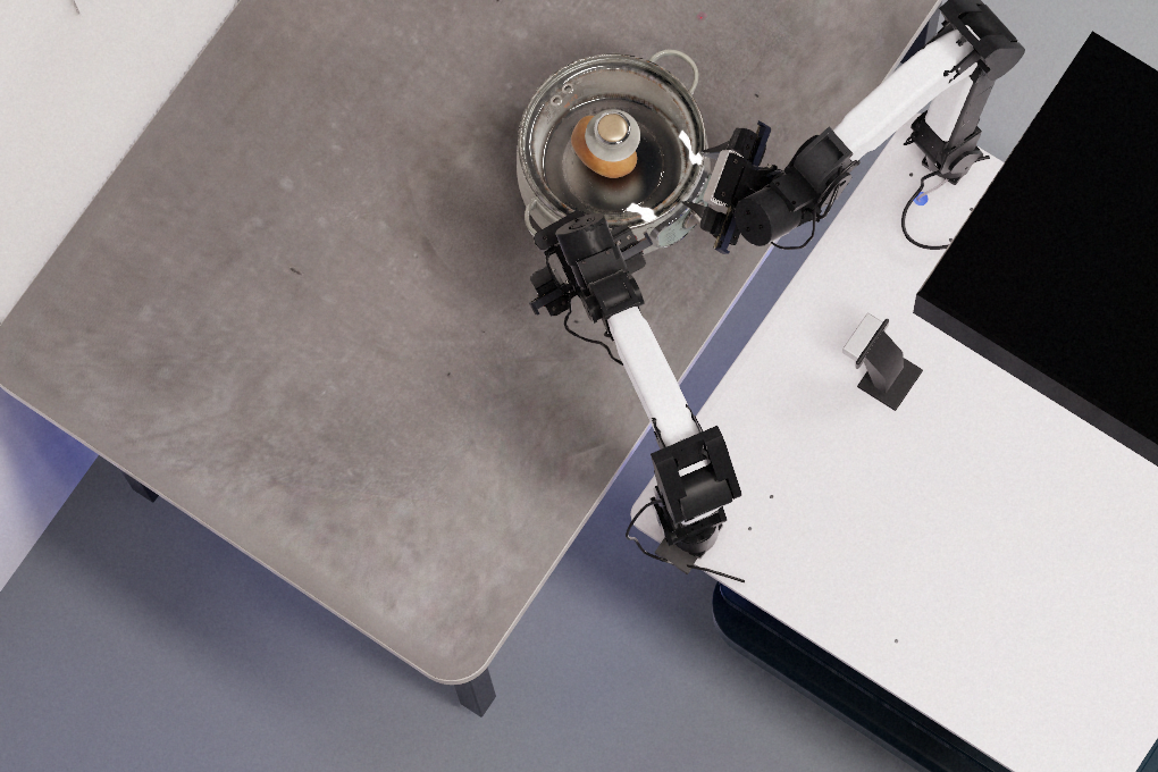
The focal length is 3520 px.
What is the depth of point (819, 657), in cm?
505.7
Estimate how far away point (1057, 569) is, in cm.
445.7
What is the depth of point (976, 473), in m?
4.493
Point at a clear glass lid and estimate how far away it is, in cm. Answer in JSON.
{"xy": [622, 127], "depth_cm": 441.5}
